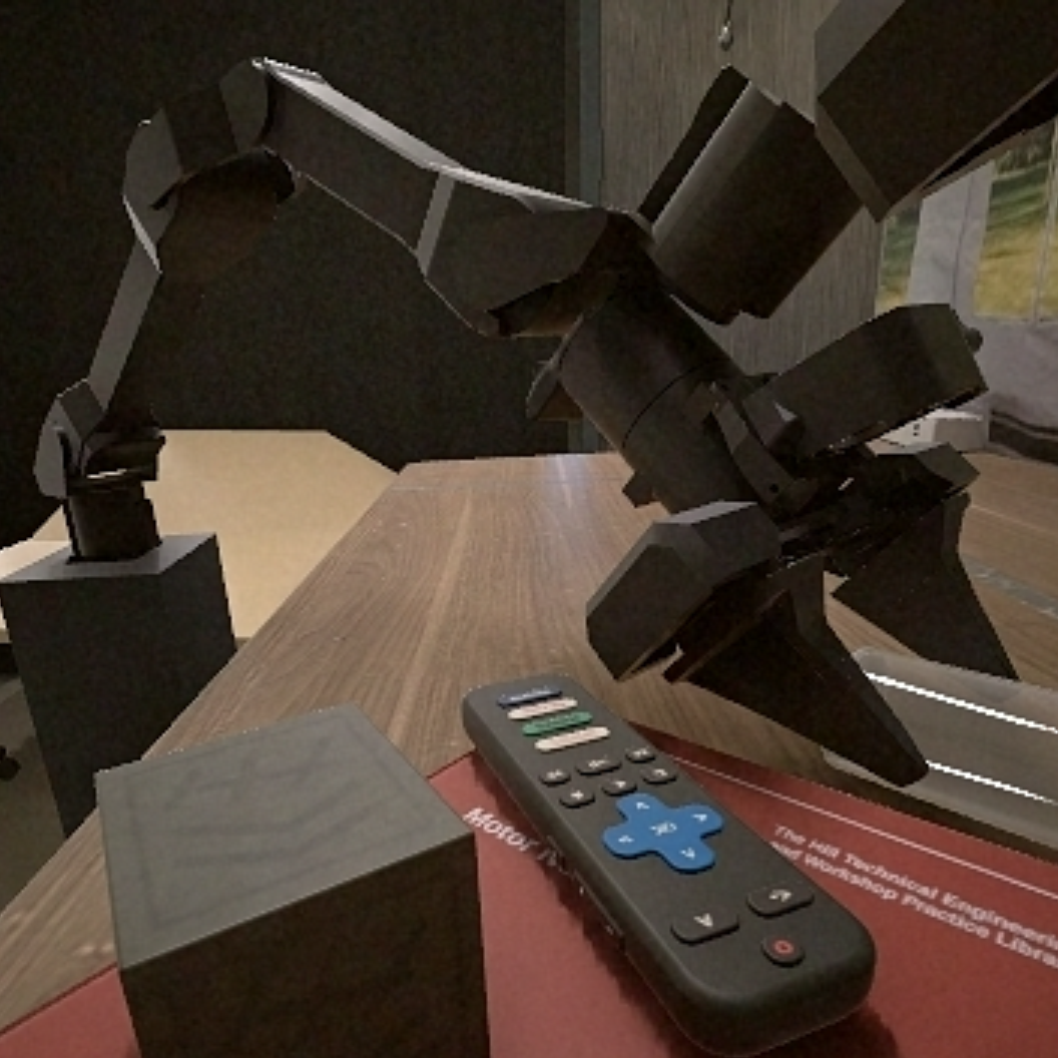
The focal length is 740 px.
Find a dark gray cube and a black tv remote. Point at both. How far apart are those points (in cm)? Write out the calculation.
Dark gray cube: at (362, 1023), depth ≈ 11.5 cm
Black tv remote: at (680, 909), depth ≈ 14.3 cm
Difference in the image plane ≈ 5.8 cm
Depth difference = 14.3 - 11.5 = 2.8 cm
Straight-line distance = sqrt(difference in the image plane^2 + depth difference^2) = sqrt(5.8^2 + 2.8^2) = 6.4 cm
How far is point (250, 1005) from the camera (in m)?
0.104
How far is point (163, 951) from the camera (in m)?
0.096
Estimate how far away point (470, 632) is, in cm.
44.0
